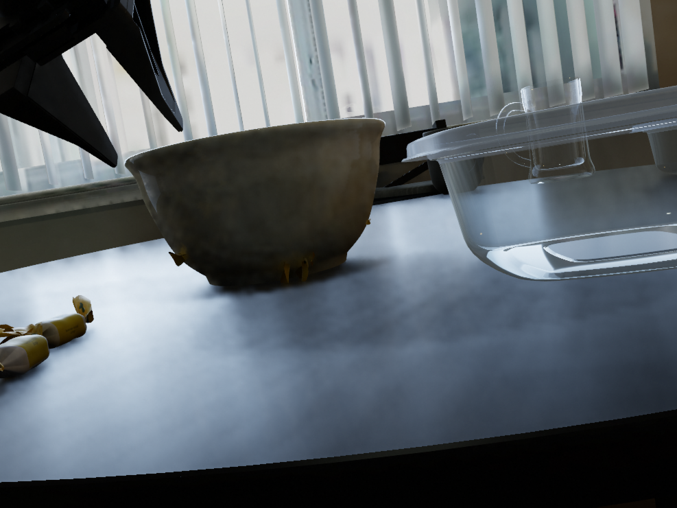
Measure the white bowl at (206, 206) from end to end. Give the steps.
Real size ≈ 12.9 cm
Edge pixels: (155, 221), (375, 187)
Apparent size = sqrt((375 - 155)^2 + (221 - 187)^2) = 223 px
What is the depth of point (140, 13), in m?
0.358
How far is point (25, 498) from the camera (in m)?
0.116
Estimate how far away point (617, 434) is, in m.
0.102
